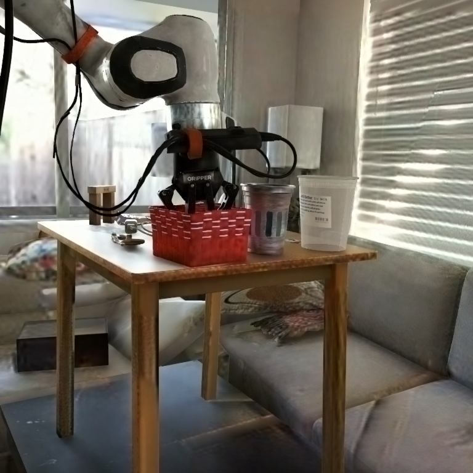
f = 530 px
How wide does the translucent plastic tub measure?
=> Roughly 4 inches
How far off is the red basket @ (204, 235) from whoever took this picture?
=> Roughly 32 inches
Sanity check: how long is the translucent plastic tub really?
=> Roughly 6 inches
